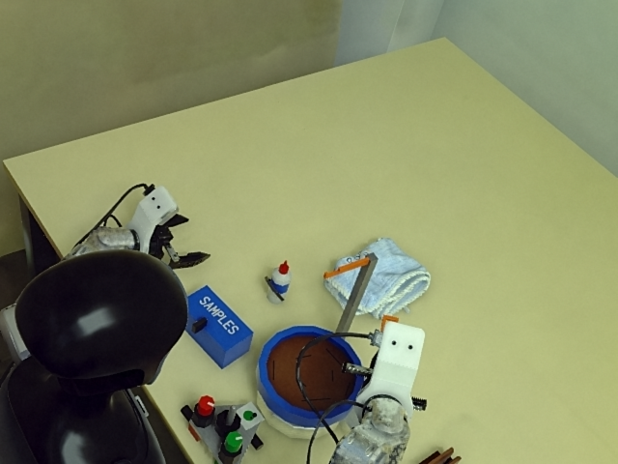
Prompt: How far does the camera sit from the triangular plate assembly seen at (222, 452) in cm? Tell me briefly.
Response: Estimated at 100.0 centimetres.

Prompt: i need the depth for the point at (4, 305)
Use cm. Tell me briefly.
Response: Looks like 203.0 centimetres.

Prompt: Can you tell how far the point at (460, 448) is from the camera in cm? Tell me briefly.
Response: Depth: 115.1 centimetres.

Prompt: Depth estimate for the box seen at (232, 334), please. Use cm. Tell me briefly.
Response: The box seen at (232, 334) sits about 114.3 centimetres away.

